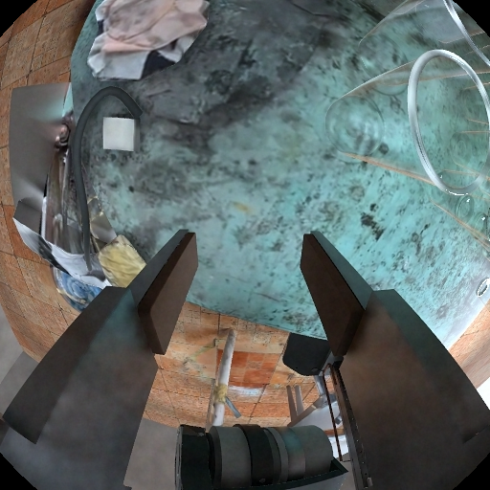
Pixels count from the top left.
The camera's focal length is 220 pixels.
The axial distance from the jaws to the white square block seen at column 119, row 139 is 13 cm.
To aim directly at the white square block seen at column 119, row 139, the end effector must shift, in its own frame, up.
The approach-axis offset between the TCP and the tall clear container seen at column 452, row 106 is 3 cm.
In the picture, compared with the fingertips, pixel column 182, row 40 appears higher.
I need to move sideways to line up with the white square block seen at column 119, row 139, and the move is 13 cm left.
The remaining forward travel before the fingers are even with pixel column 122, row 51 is 13 cm.
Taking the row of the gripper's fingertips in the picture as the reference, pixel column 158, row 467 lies below it.
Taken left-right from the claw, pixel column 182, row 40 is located 6 cm left.
